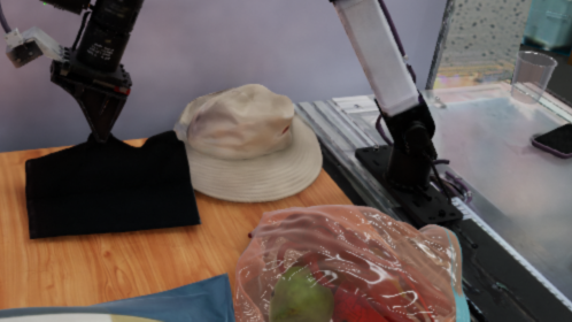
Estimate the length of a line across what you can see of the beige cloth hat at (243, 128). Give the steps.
Actual size ≈ 18.5 cm
Opposite edges: (230, 88), (268, 202)
Size in pixels = √((268 − 230)² + (202 − 88)²) = 120 px
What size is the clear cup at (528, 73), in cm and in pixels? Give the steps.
Actual size ≈ 11.3 cm
Opposite edges: (516, 101), (539, 52)
Size in pixels = √((539 − 516)² + (101 − 52)²) = 54 px
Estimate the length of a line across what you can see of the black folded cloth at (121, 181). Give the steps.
Actual size ≈ 22.2 cm
Opposite edges: (25, 188), (190, 176)
Size in pixels = √((190 − 25)² + (188 − 176)²) = 165 px
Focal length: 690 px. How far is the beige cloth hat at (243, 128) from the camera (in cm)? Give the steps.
Distance from the camera = focal length × actual size ÷ size in pixels = 690 × 18.5 ÷ 120 = 106.4 cm
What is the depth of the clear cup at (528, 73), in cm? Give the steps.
Distance from the camera = focal length × actual size ÷ size in pixels = 690 × 11.3 ÷ 54 = 144.4 cm
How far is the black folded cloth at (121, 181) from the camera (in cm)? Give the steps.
Distance from the camera = focal length × actual size ÷ size in pixels = 690 × 22.2 ÷ 165 = 92.8 cm
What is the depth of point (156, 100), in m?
1.180
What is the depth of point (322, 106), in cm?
129.7
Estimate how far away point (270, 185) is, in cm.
100.8
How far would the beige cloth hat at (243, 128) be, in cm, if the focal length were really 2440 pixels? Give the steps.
Distance from the camera = focal length × actual size ÷ size in pixels = 2440 × 18.5 ÷ 120 = 376.2 cm
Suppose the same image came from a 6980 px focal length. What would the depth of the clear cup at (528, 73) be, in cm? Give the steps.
Distance from the camera = focal length × actual size ÷ size in pixels = 6980 × 11.3 ÷ 54 = 1460.6 cm
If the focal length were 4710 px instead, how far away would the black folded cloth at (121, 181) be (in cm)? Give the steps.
Distance from the camera = focal length × actual size ÷ size in pixels = 4710 × 22.2 ÷ 165 = 633.7 cm
